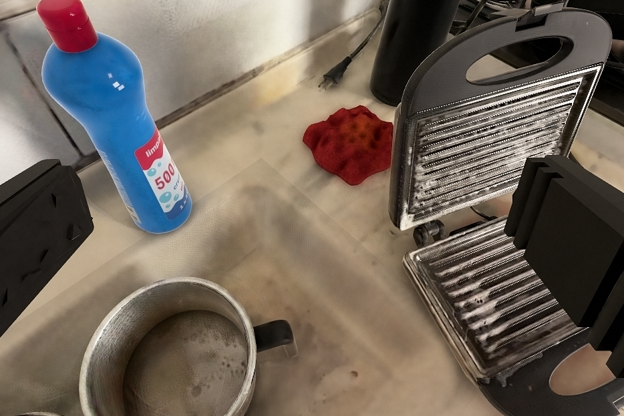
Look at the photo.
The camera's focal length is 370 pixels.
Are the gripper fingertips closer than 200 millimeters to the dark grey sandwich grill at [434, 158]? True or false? False.
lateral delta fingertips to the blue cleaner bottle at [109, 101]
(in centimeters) Left by 14.5 centimeters.
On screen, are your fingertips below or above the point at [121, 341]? Above.
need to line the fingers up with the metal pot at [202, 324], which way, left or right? Left.
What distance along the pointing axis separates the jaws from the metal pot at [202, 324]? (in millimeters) 230 millimeters.
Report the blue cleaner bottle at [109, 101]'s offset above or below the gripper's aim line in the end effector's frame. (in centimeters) Down by 4.0 centimeters.
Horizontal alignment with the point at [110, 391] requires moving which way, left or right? Left.
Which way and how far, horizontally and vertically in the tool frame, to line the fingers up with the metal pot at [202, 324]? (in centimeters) Left by 12.1 centimeters, down by 30.5 centimeters.
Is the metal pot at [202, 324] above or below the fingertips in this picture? Below.
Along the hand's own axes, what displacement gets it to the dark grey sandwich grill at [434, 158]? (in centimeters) Right by 11.9 centimeters, down by 10.8 centimeters, forward by 25.9 centimeters.
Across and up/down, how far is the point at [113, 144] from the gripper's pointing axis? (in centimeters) Left by 16.3 centimeters, down by 8.3 centimeters.
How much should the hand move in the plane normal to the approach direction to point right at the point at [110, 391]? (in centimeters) Left by 18.9 centimeters, down by 30.4 centimeters.
